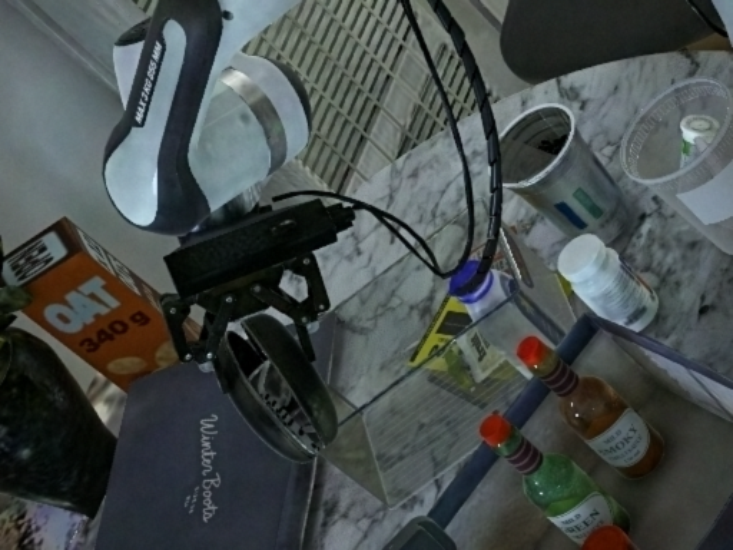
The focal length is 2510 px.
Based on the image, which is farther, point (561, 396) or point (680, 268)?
point (680, 268)

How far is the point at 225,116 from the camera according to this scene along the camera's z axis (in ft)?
6.531

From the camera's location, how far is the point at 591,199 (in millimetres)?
2375

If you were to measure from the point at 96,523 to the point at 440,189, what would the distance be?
0.512 m

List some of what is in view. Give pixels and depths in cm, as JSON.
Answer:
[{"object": "metal cup", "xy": [593, 205], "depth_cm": 237.9}, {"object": "hot sauce bottle", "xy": [627, 428], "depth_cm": 215.6}, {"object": "green bottle", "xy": [540, 481], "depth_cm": 210.5}]

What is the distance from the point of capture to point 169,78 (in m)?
1.896

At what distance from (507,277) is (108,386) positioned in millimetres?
916

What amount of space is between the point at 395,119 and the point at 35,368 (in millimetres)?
960

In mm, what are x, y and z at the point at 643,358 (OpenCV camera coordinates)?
(241, 73, 2189)

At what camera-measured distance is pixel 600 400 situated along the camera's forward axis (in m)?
2.135

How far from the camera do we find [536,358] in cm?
210.2

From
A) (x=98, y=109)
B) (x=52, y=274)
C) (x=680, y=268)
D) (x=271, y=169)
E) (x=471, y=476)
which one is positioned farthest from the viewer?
(x=98, y=109)

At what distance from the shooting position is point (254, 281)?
218.7 centimetres

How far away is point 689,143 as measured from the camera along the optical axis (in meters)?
2.237

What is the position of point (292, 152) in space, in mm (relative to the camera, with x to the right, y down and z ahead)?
(-60, -99, 2042)

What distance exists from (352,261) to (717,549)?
806 millimetres

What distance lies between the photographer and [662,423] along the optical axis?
2.216 metres

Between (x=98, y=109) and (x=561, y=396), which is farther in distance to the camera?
(x=98, y=109)
